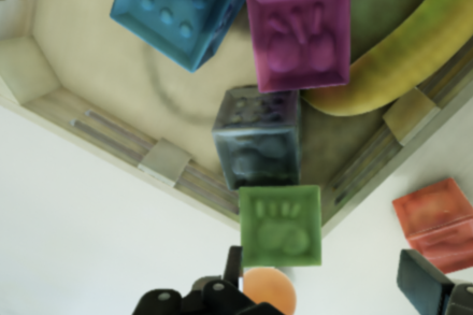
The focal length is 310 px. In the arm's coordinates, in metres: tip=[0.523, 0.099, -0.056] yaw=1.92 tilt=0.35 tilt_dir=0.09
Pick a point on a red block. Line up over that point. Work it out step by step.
Red block: pixel (461, 235)
Where the gripper would land: (313, 213)
Offset right in the picture: about 0.123 m
Offset up in the picture: about -0.038 m
Picture right, in the arm's axes = (cos(yaw), sin(yaw)) = (cos(1.92), sin(1.92)) = (-0.342, 0.940)
Picture up, in the arm's axes = (-sin(yaw), cos(yaw)) = (-0.940, -0.342)
Move = offset right * picture right + offset up * picture up = 0.123 * (-0.342, 0.940) + (-0.038) * (-0.940, -0.342) = (-0.006, 0.129) m
Target = tip + move = (0.523, 0.099) + (-0.006, 0.129) = (0.517, 0.228) m
Length of the move = sqrt((-0.006)^2 + 0.129^2) = 0.129 m
Lined up before the move (within 0.02 m)? 0.129 >= 0.02, so no
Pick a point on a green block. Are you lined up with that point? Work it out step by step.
Green block: pixel (288, 212)
Where the gripper would land: (313, 213)
Offset right in the picture: about -0.016 m
Offset up in the picture: about -0.001 m
Picture right, in the arm's axes = (cos(yaw), sin(yaw)) = (cos(1.92), sin(1.92)) = (-0.342, 0.940)
Picture up, in the arm's axes = (-sin(yaw), cos(yaw)) = (-0.940, -0.342)
Move = offset right * picture right + offset up * picture up = -0.016 * (-0.342, 0.940) + (-0.001) * (-0.940, -0.342) = (0.006, -0.015) m
Target = tip + move = (0.523, 0.099) + (0.006, -0.015) = (0.529, 0.084) m
Length of the move = sqrt(0.006^2 + (-0.015)^2) = 0.016 m
Lined up (within 0.02 m)? 0.016 < 0.02, so yes
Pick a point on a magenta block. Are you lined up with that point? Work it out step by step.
Magenta block: pixel (317, 24)
Where the gripper would land: (313, 213)
Offset right in the picture: about -0.008 m
Offset up in the picture: about 0.106 m
Picture right, in the arm's axes = (cos(yaw), sin(yaw)) = (cos(1.92), sin(1.92)) = (-0.342, 0.940)
Picture up, in the arm's axes = (-sin(yaw), cos(yaw)) = (-0.940, -0.342)
Move = offset right * picture right + offset up * picture up = -0.008 * (-0.342, 0.940) + 0.106 * (-0.940, -0.342) = (-0.097, -0.044) m
Target = tip + move = (0.523, 0.099) + (-0.097, -0.044) = (0.426, 0.055) m
Length of the move = sqrt((-0.097)^2 + (-0.044)^2) = 0.107 m
Lined up (within 0.02 m)? 0.107 >= 0.02, so no
